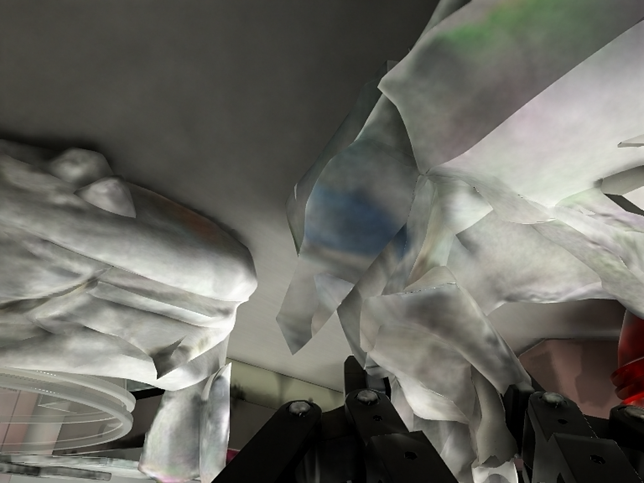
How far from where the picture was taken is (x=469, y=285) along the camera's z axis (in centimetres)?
14.9

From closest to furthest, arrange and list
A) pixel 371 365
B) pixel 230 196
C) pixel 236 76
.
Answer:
pixel 371 365 → pixel 236 76 → pixel 230 196

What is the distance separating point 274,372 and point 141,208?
1.146 feet

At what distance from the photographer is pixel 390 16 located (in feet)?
0.44

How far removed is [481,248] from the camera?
0.463 ft

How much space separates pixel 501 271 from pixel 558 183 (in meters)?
0.06

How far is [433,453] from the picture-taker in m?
0.09

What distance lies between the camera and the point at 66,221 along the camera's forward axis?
0.17 metres

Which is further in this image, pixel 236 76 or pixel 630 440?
pixel 236 76

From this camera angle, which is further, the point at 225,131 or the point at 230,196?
the point at 230,196

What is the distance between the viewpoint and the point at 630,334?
303 mm

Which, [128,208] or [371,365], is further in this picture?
[128,208]

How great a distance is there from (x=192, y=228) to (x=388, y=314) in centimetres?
13.3

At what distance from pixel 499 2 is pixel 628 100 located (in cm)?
2.7

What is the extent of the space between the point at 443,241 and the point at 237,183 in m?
0.11

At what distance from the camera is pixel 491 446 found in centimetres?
12.2

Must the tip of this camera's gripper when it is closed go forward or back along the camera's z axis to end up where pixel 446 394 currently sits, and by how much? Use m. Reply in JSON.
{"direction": "back", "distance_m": 0.028}

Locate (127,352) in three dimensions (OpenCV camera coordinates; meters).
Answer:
(-0.098, 0.056, 0.213)

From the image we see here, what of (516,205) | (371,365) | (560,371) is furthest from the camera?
(560,371)

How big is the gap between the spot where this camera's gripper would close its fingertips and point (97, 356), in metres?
0.15

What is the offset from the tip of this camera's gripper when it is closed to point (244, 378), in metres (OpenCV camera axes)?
(-0.122, 0.100, 0.295)

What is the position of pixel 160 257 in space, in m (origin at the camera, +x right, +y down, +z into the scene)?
(-0.073, 0.007, 0.191)

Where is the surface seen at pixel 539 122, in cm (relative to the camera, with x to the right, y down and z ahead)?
(3.9, -2.1, 7.5)

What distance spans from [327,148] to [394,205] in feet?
0.14

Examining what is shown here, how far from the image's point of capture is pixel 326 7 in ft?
0.43

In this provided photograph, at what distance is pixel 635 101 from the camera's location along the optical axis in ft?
0.23

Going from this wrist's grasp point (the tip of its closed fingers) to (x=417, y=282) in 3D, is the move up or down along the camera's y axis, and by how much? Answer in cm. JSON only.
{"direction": "up", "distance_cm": 3.5}
